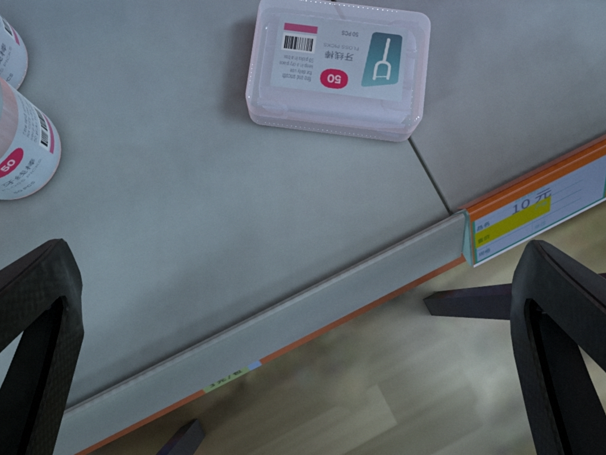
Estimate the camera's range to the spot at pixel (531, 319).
The camera is 4.1 inches from the spot at pixel (531, 319).
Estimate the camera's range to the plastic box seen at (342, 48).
The camera is 9.0 inches from the plastic box seen at (342, 48).
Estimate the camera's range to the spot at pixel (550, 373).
The camera is 3.8 inches from the spot at pixel (550, 373).
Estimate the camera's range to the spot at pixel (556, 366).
The camera is 3.8 inches from the spot at pixel (556, 366).
